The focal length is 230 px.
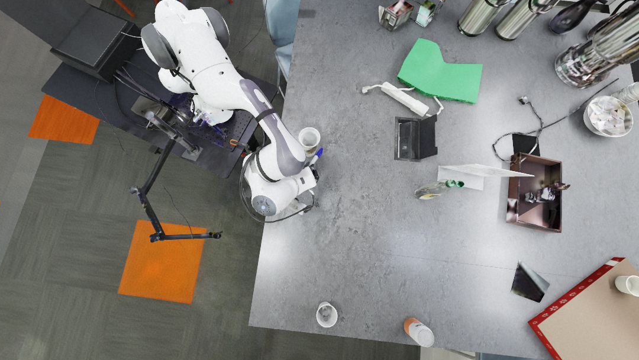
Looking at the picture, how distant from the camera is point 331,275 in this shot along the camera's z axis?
0.981 meters

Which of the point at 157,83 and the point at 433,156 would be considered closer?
the point at 433,156

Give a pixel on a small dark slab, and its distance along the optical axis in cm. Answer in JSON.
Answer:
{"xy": [533, 283], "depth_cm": 102.3}

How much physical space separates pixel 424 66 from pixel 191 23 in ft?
3.603

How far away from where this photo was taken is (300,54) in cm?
125.7

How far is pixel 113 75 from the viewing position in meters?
1.266

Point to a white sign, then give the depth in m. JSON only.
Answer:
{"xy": [475, 172], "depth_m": 1.066}

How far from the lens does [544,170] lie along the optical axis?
45.47 inches

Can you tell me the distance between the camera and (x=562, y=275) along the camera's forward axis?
1.041 m

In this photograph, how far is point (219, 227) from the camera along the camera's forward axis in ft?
6.352

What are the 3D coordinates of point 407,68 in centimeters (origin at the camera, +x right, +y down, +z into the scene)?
(43.3, -55.1, 122.1)

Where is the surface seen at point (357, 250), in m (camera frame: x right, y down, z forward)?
(0.160, 0.312, 1.016)

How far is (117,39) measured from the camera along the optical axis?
124.3 centimetres

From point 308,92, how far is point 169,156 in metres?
1.601

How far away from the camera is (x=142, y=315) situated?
1724 mm

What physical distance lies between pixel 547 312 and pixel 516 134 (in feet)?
2.615

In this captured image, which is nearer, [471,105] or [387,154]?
[387,154]

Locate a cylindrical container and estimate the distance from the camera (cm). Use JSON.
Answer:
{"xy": [420, 337], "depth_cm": 83.6}

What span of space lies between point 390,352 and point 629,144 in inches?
73.76

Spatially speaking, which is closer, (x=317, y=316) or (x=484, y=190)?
(x=317, y=316)

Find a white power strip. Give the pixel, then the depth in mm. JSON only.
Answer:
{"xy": [410, 101], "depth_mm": 1179}
